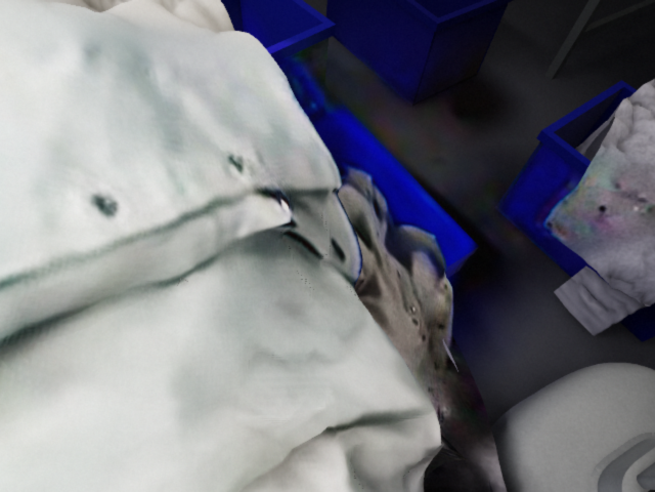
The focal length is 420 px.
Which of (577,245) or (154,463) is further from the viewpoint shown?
(577,245)

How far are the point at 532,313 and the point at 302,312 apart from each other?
1200 millimetres

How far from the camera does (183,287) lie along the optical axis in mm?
239

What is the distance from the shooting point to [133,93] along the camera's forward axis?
293 millimetres

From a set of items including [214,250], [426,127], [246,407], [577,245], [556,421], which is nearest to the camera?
[246,407]

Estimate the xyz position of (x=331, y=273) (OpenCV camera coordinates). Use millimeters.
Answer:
(3, 20, 305)

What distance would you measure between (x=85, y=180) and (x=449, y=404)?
66.2cm

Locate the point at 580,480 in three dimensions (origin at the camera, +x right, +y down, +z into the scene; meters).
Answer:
(0.481, 0.444, 0.777)

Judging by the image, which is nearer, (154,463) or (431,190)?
(154,463)

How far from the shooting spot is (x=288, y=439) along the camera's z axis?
0.216 meters

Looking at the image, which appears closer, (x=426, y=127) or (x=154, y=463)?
(x=154, y=463)

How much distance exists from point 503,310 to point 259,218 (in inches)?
46.07

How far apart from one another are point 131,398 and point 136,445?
2.0cm

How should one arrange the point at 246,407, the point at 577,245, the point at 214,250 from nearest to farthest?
the point at 246,407, the point at 214,250, the point at 577,245

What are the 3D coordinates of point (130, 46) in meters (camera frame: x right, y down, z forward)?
(-0.154, -0.156, 0.334)

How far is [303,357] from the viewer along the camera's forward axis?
0.795 ft

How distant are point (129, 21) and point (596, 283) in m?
1.246

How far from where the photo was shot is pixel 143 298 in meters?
0.235

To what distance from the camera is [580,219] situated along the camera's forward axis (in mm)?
1107

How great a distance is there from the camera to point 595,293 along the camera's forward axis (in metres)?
1.156

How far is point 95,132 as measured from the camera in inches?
9.66

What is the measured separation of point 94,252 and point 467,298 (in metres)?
1.205

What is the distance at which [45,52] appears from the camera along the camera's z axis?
0.286 meters
